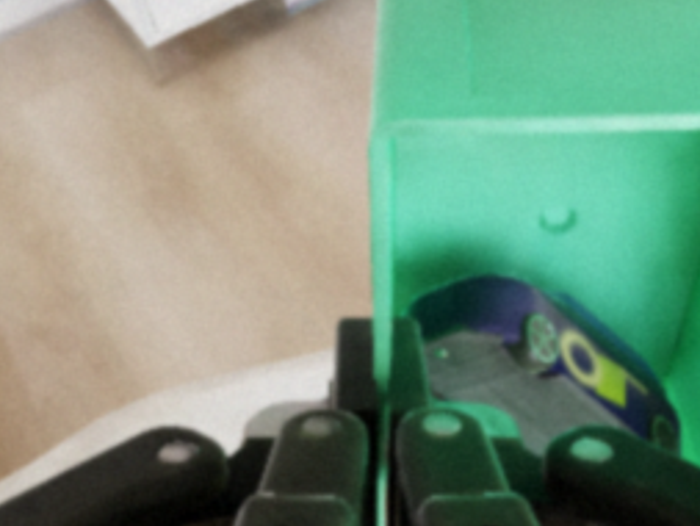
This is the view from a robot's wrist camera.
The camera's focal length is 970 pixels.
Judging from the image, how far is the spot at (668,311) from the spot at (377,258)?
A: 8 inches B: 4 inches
B
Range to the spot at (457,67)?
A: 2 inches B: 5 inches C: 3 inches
B
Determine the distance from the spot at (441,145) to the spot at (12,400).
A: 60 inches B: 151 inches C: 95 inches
A
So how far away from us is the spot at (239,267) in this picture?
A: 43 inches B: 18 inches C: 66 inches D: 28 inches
C
